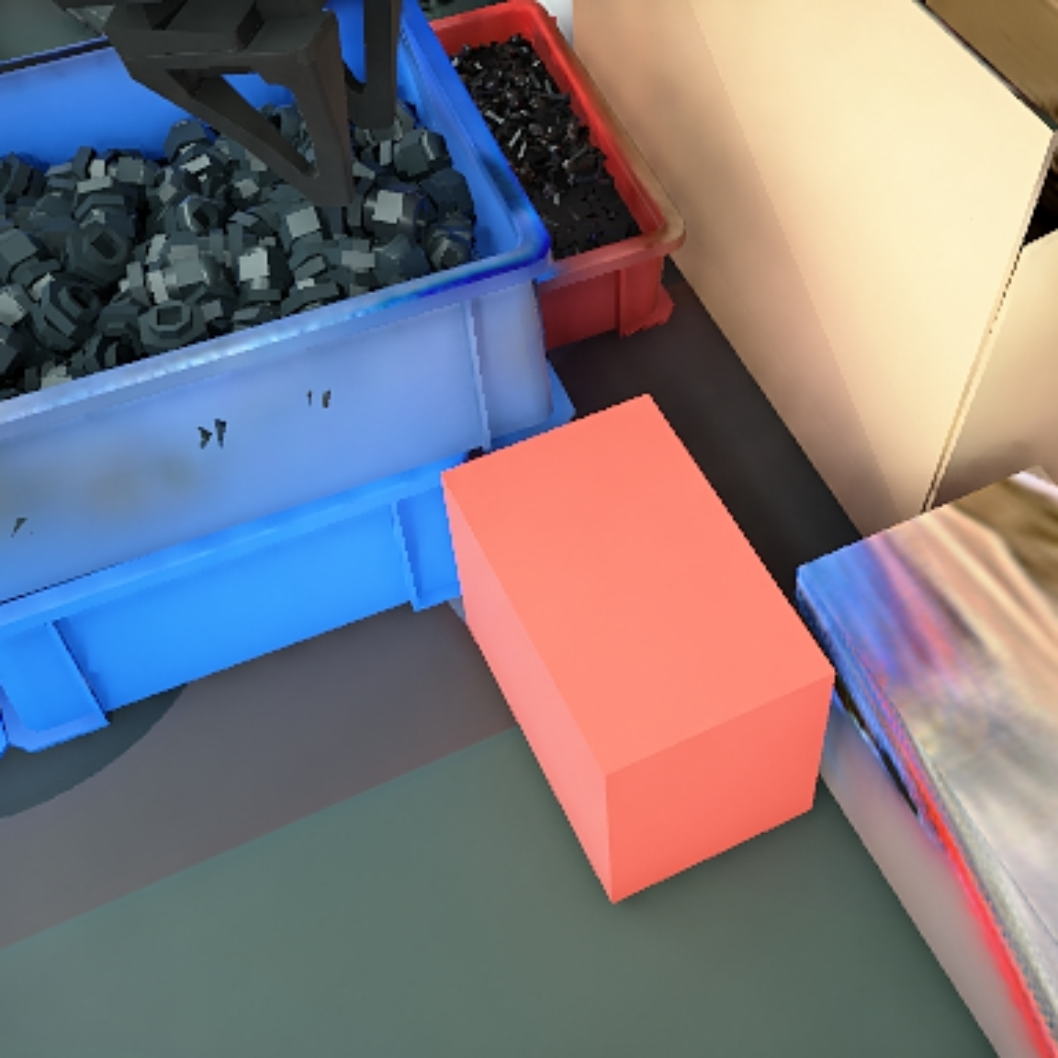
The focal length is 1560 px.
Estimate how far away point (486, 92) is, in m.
0.742
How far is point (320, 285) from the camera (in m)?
0.531
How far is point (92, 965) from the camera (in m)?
0.531
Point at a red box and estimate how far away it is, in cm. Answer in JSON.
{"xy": [668, 621], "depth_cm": 49.8}
